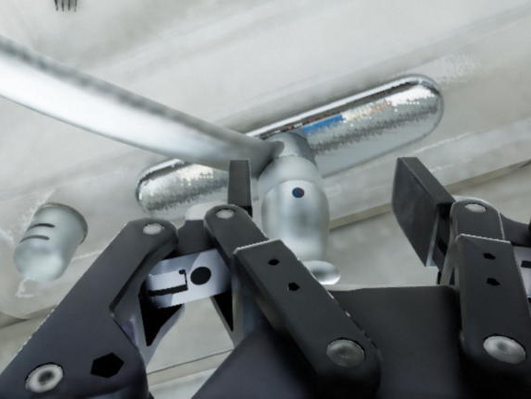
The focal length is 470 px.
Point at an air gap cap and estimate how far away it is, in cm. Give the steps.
Pixel: (53, 245)
Opposite edges: (30, 279), (70, 207)
Size in pixels = √((70 - 30)² + (279 - 207)²) = 82 px
Real size ≈ 6.7 cm
Depth = focal length · real size / size in pixels = 470 · 6.7 / 82 = 38.4 cm
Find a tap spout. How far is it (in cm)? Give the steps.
Pixel: (107, 108)
Opposite edges: (70, 124), (91, 75)
Size in pixels = √((91 - 70)² + (124 - 75)²) = 53 px
Real size ≈ 2.6 cm
Depth = focal length · real size / size in pixels = 470 · 2.6 / 53 = 23.1 cm
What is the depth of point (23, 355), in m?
0.081
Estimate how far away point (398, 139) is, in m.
0.369
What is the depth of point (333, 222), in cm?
43.1
